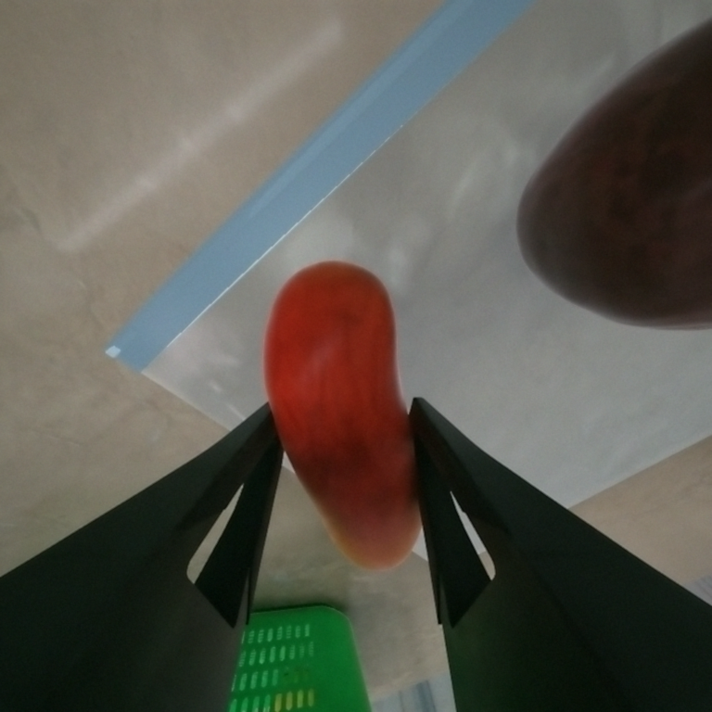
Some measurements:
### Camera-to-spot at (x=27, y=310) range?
103 mm

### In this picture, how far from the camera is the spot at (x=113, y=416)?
128 mm

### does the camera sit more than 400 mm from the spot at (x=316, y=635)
no

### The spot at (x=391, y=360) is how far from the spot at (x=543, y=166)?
74 mm

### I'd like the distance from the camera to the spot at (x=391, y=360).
65 mm

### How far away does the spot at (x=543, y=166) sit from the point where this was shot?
76 mm

